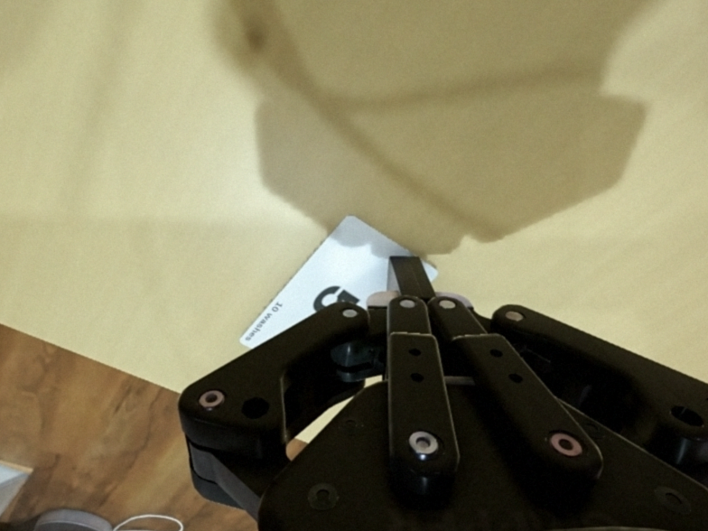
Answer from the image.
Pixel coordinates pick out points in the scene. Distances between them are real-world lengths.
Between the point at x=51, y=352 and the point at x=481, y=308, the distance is 91.8 centimeters.
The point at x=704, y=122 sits 14.8 centimeters from the camera.
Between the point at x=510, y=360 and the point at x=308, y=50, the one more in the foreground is the point at x=510, y=360.
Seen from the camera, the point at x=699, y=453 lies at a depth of 8.5 centimeters.
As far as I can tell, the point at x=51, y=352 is 79.3 centimeters from the camera.
